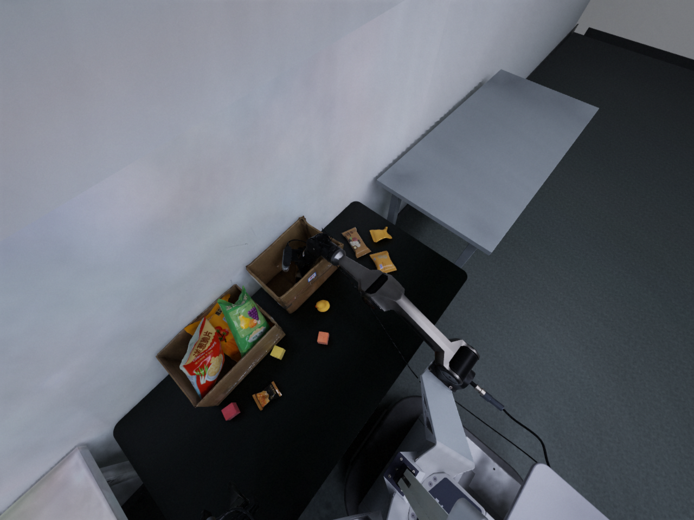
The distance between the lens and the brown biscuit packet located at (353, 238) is 1.144 m.
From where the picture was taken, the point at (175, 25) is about 0.414 m away.
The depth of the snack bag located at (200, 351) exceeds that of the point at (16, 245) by 0.330 m.
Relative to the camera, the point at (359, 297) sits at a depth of 1.041 m.
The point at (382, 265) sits 1.078 m from the camera.
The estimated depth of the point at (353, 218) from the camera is 1.215 m.
